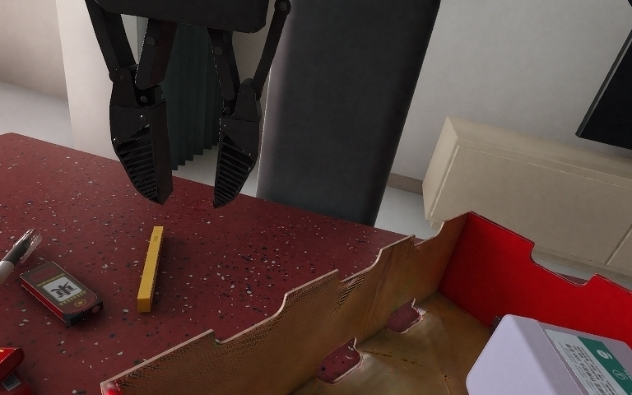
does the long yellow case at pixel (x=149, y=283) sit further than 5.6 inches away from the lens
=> yes
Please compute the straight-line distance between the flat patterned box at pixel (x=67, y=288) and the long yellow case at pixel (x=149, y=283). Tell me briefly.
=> 2.2 inches
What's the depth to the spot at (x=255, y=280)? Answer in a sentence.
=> The spot at (x=255, y=280) sits about 13.0 inches away.
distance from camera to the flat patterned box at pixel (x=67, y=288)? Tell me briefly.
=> Somewhere near 10.6 inches.
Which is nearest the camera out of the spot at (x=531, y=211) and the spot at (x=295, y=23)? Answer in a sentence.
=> The nearer one is the spot at (x=295, y=23).
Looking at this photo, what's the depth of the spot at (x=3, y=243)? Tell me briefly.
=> Close to 12.4 inches.
